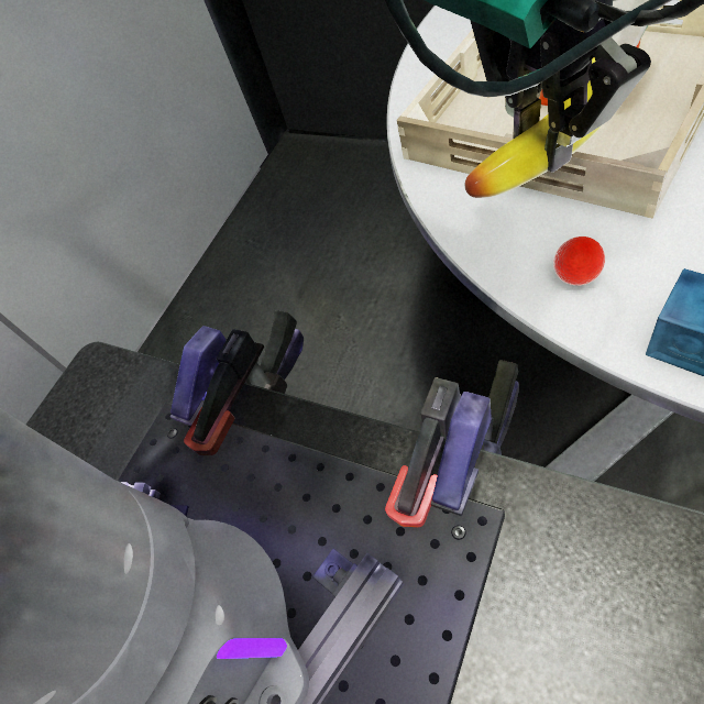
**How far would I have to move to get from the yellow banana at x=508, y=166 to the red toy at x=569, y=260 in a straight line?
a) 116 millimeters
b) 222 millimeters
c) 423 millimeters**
a

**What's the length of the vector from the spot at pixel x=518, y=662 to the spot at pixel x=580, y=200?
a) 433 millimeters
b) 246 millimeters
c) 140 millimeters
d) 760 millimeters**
a

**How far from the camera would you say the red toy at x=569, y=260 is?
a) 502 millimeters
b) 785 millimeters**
a

